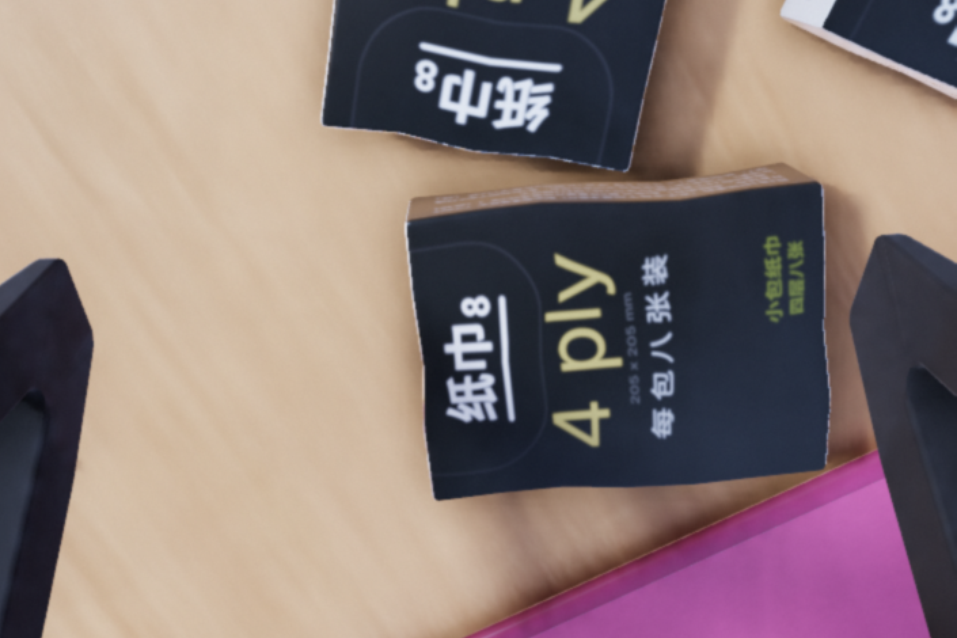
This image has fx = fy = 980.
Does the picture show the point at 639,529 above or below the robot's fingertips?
below
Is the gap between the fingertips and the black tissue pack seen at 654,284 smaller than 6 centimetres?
yes
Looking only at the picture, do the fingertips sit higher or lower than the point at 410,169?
lower
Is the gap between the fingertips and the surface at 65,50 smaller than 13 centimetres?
yes
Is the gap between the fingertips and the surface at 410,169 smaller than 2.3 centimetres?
no
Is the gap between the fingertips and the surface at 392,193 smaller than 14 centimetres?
yes
